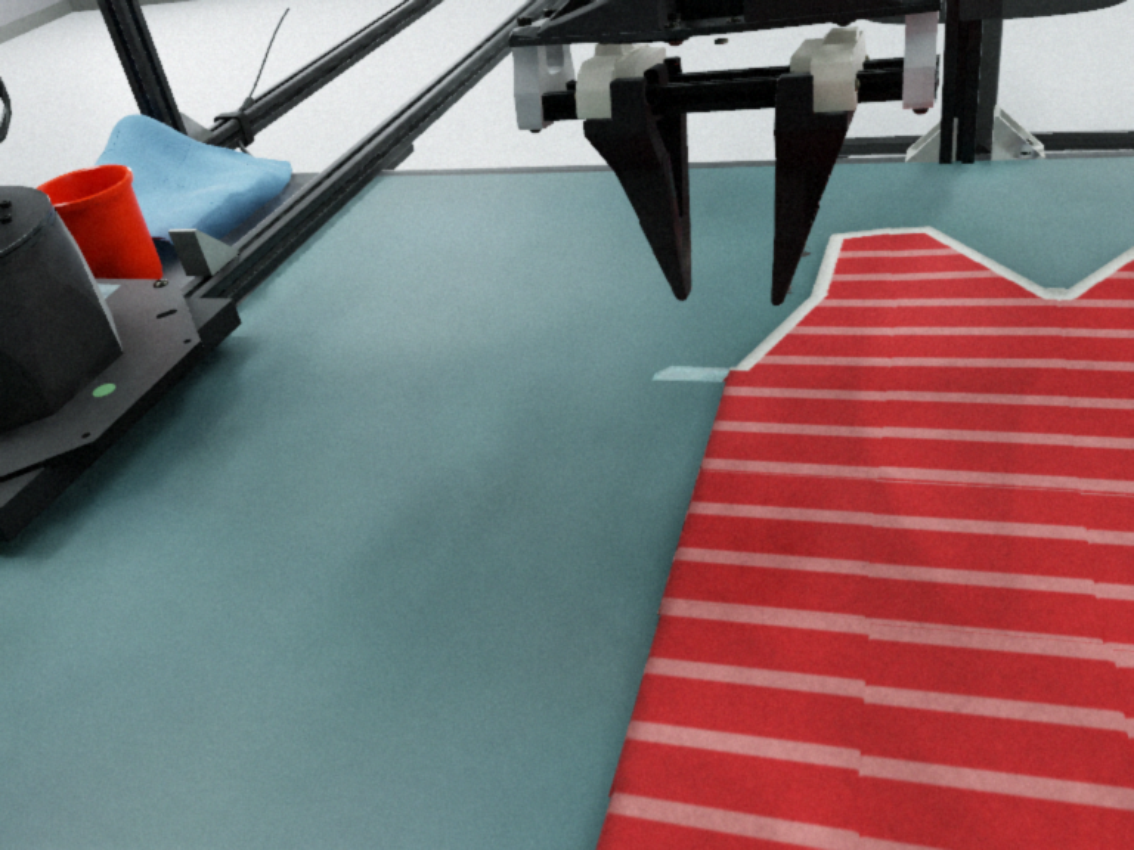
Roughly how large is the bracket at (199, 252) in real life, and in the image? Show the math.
Real size ≈ 3.7 cm
Edge pixels: (176, 252), (238, 252)
Size in the image = 238 - 176 = 62 px
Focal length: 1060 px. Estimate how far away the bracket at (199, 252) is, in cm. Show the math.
Depth = focal length * real size / size in the image = 1060 * 3.7 / 62 = 63.3 cm
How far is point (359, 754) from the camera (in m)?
0.340
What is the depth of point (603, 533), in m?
0.409
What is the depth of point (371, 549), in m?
0.423
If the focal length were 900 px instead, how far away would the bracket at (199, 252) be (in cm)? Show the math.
Depth = focal length * real size / size in the image = 900 * 3.7 / 62 = 53.7 cm
